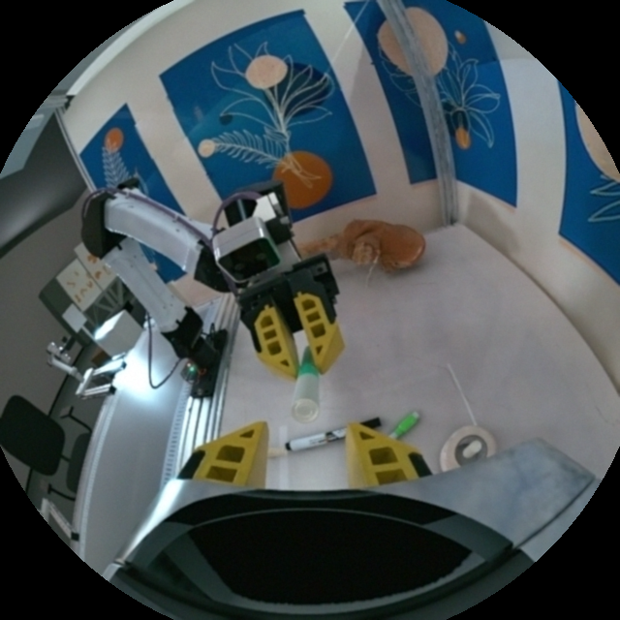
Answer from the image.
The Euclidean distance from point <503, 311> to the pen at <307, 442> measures 417 millimeters.
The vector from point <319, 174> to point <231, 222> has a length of 418 millimeters.
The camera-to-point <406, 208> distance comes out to 621 millimeters.
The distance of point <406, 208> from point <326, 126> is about 335 millimeters.
